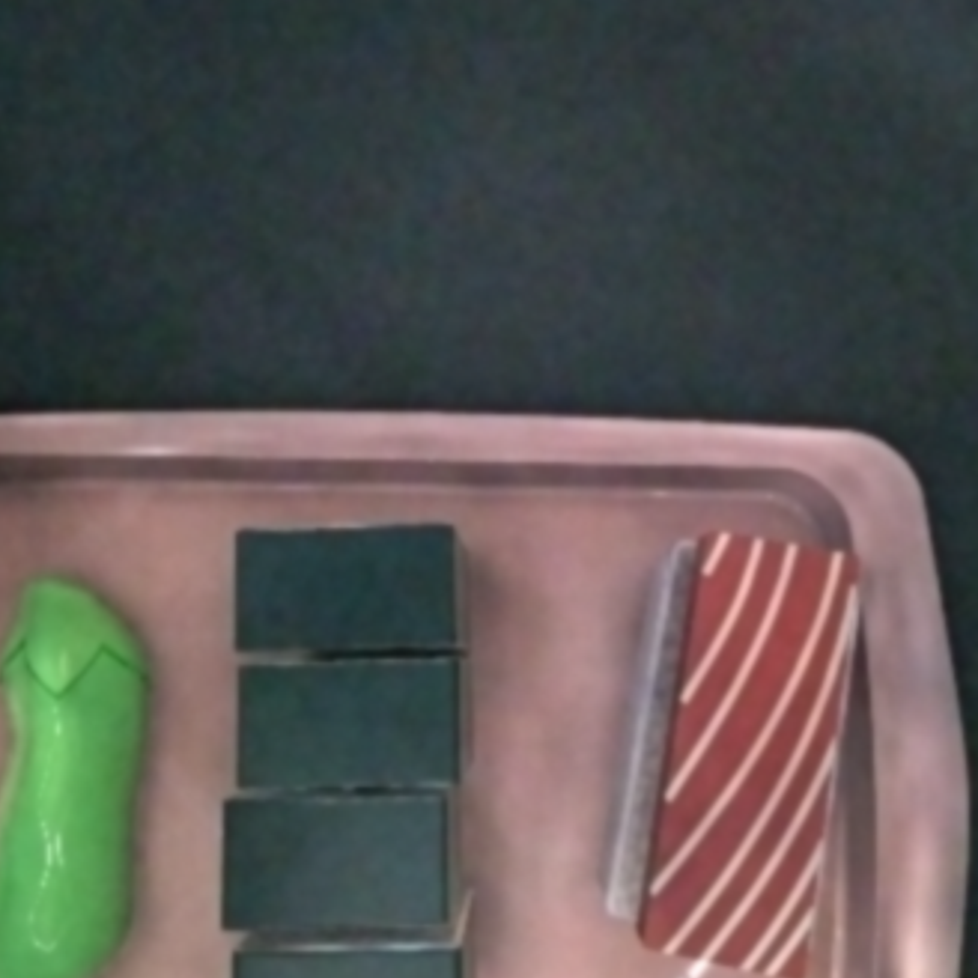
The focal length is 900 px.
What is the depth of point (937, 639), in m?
0.180
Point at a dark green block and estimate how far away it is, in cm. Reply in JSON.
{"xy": [302, 597], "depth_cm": 15.3}
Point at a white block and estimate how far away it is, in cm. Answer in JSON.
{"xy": [630, 875], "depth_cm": 16.2}
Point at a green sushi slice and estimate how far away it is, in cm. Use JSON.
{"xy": [401, 746], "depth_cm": 15.0}
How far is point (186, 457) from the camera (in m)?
0.186
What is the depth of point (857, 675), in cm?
18.2
